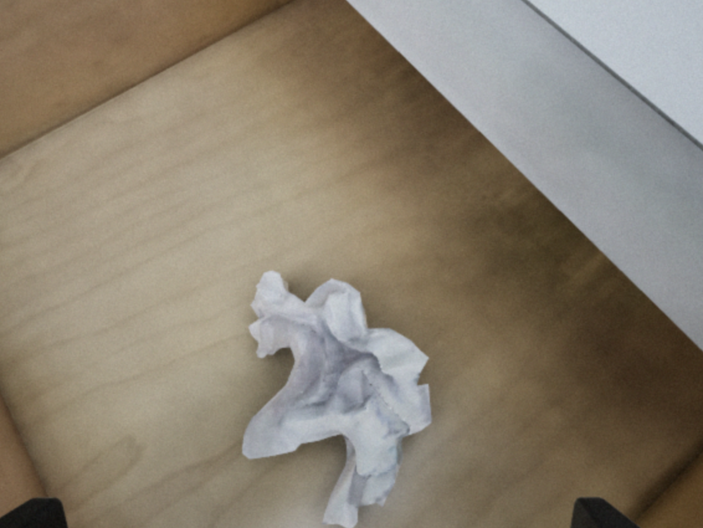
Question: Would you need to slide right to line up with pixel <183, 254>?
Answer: no

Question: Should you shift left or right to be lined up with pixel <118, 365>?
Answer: left

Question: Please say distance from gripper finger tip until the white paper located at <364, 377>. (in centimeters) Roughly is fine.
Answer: 9 cm

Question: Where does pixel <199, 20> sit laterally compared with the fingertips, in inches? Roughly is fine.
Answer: left by 4 in

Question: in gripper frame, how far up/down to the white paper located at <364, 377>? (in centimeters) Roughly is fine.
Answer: down by 3 cm

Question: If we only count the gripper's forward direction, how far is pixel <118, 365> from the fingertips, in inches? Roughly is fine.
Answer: 5 in

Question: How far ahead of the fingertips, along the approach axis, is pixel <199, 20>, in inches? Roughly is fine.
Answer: 9 in

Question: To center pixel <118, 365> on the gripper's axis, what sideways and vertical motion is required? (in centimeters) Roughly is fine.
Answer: left by 11 cm / down by 4 cm

